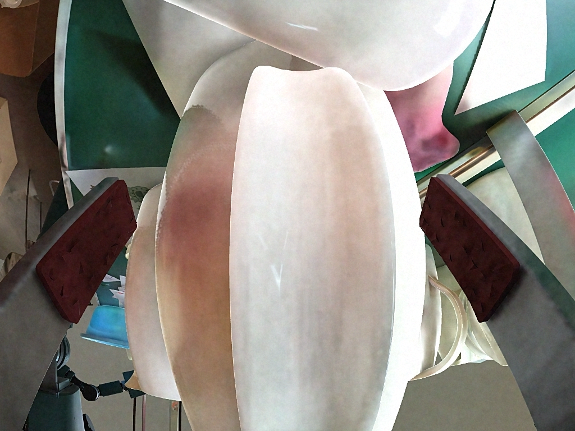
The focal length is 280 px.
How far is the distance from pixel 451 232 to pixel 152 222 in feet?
0.767

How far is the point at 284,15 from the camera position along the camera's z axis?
6.1 centimetres

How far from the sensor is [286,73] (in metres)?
0.064

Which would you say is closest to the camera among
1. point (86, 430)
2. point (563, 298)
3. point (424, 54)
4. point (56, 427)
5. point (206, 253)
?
point (563, 298)

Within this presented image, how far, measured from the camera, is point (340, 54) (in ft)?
0.238

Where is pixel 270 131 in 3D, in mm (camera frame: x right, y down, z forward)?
(-3, -14, 45)

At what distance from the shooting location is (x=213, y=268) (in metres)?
0.084

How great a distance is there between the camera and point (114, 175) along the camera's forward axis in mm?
244

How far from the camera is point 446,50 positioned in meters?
0.061

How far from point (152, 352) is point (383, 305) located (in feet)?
0.703

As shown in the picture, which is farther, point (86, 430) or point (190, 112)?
point (86, 430)

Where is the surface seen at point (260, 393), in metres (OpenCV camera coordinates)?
(-0.004, 0.027, 0.037)

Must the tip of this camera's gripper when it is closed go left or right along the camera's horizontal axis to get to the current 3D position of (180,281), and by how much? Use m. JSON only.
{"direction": "left", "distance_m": 0.033}

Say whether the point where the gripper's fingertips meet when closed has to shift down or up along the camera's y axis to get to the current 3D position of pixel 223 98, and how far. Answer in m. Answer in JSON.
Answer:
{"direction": "up", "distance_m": 0.048}

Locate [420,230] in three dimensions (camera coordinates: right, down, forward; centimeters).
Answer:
(5.6, 0.6, 11.0)

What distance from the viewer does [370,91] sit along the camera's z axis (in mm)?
129

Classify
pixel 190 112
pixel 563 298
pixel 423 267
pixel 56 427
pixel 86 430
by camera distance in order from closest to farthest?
pixel 563 298 < pixel 423 267 < pixel 190 112 < pixel 56 427 < pixel 86 430

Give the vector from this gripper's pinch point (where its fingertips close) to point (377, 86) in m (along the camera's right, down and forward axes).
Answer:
(0.035, -0.042, 0.013)

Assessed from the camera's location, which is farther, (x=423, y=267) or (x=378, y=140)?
(x=423, y=267)

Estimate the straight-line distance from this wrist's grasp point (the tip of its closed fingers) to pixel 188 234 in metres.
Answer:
0.036

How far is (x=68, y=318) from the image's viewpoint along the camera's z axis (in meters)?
0.045

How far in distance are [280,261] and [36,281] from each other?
0.048 metres

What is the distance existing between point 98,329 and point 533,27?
3.825ft

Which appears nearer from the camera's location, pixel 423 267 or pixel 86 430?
pixel 423 267

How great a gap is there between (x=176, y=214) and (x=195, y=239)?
18mm

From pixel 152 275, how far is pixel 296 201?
205mm

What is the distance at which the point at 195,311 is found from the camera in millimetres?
84
